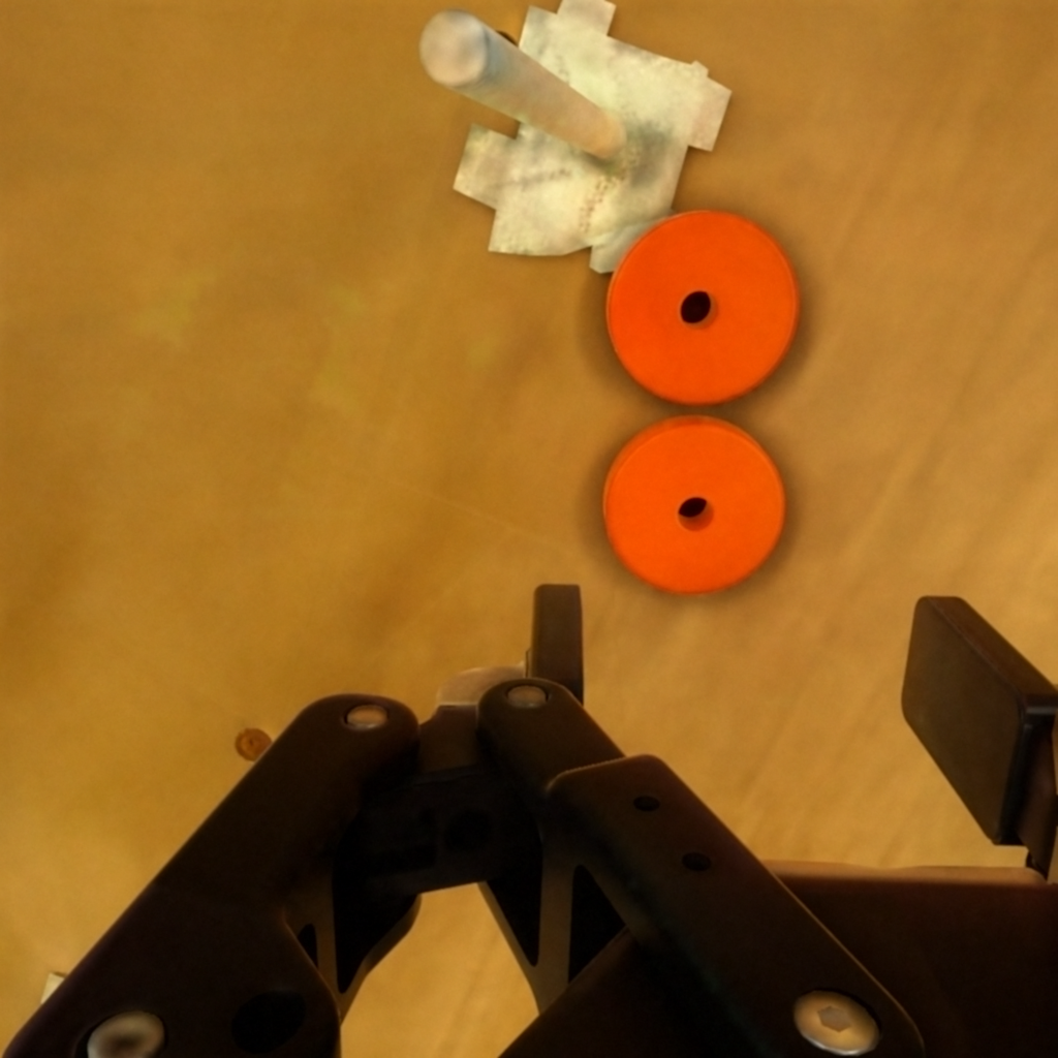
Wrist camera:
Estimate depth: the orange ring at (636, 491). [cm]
roughly 20.7 cm
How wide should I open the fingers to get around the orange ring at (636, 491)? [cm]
roughly 3.7 cm
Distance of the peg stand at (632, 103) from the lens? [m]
roughly 0.192 m
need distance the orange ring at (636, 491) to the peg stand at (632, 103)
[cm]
roughly 7.4 cm
